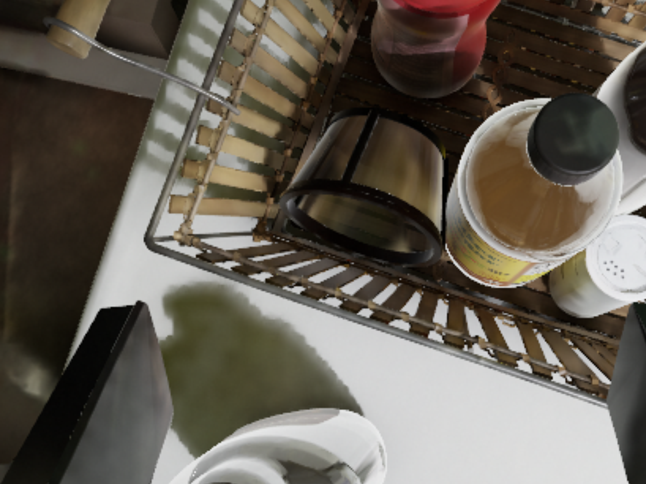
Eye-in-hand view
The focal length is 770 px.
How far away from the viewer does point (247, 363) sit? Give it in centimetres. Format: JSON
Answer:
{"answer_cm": 45.4}
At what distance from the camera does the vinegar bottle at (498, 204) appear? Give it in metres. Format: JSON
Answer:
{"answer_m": 0.302}
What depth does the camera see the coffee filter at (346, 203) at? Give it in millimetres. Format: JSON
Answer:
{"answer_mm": 449}
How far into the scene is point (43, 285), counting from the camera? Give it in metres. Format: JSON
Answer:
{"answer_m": 1.416}
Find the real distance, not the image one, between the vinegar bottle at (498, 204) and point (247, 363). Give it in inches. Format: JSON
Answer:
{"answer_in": 8.2}
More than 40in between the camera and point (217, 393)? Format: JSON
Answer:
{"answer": false}
